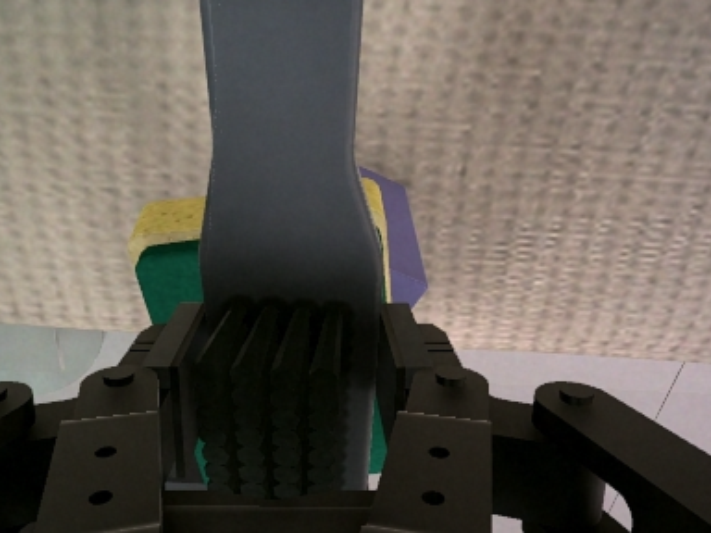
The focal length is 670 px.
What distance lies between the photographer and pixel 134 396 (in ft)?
0.334

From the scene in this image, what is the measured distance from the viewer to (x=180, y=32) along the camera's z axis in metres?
0.251

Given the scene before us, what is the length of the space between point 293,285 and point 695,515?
0.267 feet

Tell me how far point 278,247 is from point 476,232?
18.6cm

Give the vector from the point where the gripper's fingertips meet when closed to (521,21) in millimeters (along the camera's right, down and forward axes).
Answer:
(75, -111, 107)

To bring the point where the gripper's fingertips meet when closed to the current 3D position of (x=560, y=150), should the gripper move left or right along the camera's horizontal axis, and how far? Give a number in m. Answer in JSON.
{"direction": "right", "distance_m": 0.098}

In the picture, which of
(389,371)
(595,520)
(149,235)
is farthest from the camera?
(149,235)

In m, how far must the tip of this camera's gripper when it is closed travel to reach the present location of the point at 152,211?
0.075

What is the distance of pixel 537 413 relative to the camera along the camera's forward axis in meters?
0.104

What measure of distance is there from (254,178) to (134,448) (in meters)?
0.059

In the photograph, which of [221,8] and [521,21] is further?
[521,21]

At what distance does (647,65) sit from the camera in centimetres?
26.7

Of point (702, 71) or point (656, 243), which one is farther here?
point (656, 243)

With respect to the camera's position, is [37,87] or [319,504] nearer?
[319,504]

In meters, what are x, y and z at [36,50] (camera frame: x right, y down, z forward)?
(-0.122, -0.082, 0.251)

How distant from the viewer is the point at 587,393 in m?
0.103

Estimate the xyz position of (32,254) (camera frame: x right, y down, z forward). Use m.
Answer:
(-0.147, -0.005, 0.300)

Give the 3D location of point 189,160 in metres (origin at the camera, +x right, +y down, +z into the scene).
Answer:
(-0.069, -0.045, 0.279)

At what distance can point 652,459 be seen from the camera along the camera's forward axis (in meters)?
0.089

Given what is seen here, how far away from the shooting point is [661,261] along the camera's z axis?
318 millimetres

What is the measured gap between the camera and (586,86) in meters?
0.271

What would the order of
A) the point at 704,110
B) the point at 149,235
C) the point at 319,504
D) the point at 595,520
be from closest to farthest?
the point at 319,504, the point at 595,520, the point at 149,235, the point at 704,110

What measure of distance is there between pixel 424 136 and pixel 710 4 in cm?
11.3

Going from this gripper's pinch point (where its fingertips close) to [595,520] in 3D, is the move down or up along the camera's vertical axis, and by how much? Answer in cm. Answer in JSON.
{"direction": "down", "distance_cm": 2.0}

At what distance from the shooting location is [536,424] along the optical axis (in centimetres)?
10.5

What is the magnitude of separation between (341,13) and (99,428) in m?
0.073

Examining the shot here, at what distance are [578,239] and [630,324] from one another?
6.0cm
